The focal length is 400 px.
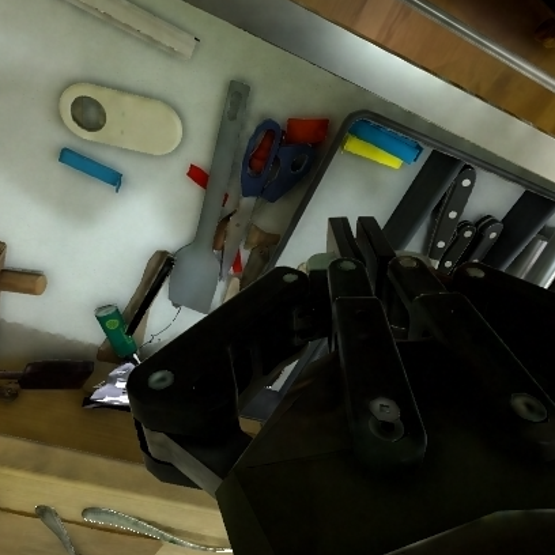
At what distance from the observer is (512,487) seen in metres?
0.07

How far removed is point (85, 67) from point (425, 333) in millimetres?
350

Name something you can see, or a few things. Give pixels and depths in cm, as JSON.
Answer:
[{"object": "dark brown utensil", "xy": [49, 370], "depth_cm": 51.2}]

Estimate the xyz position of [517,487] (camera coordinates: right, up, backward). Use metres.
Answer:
(0.039, -0.033, -0.069)

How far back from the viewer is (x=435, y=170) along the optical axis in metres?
0.35

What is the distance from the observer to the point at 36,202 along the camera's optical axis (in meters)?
0.40

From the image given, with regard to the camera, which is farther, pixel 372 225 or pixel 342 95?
pixel 342 95

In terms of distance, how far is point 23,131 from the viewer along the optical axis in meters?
0.35

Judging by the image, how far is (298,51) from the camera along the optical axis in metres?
0.17

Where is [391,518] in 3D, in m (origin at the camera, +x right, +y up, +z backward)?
(0.017, -0.036, -0.065)

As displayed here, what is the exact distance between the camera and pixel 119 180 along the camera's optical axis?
1.213ft

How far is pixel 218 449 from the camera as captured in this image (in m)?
0.08

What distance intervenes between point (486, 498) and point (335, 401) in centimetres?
2.9

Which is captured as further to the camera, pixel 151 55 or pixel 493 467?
pixel 151 55

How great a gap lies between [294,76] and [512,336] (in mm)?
282

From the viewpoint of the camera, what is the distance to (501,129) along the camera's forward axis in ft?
0.65

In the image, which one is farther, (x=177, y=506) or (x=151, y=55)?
(x=177, y=506)
